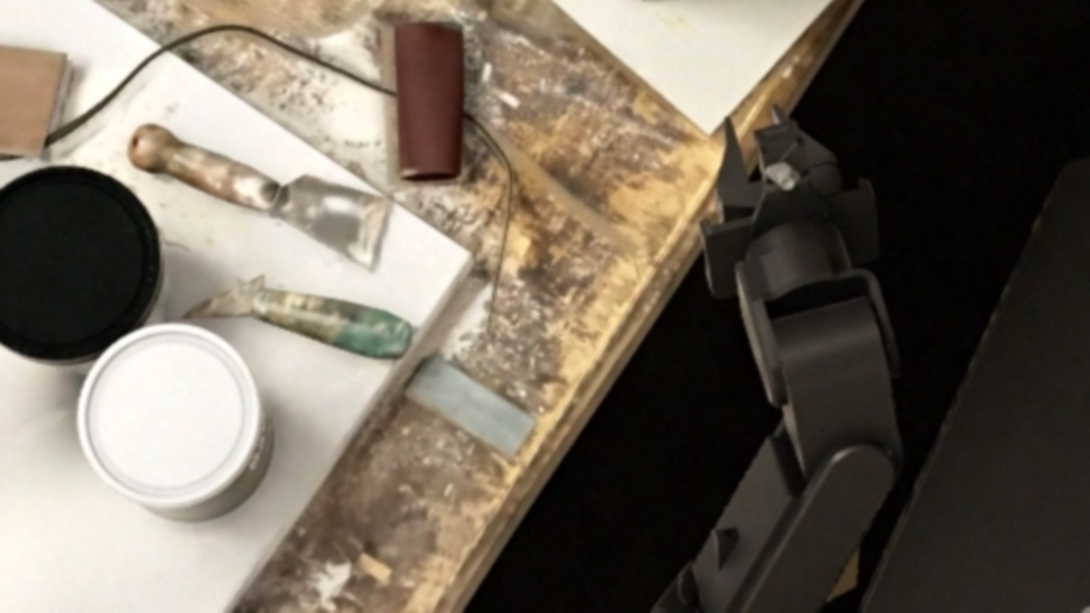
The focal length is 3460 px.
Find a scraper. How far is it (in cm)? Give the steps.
Pixel: (344, 205)
Edge pixels: (125, 153), (378, 234)
Size in the image = √((378 − 125)² + (234 − 153)²) = 266 px
Real size ≈ 17.5 cm
Distance = focal length × real size ÷ size in the image = 3460 × 17.5 ÷ 266 = 227.6 cm
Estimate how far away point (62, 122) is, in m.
2.32
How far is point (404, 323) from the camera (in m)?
2.27
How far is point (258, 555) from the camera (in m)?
2.24
